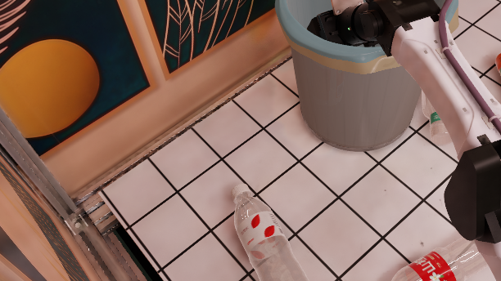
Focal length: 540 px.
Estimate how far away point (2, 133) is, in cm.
78.7
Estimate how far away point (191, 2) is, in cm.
91.9
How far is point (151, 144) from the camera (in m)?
1.070
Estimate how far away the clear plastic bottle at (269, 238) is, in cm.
81.6
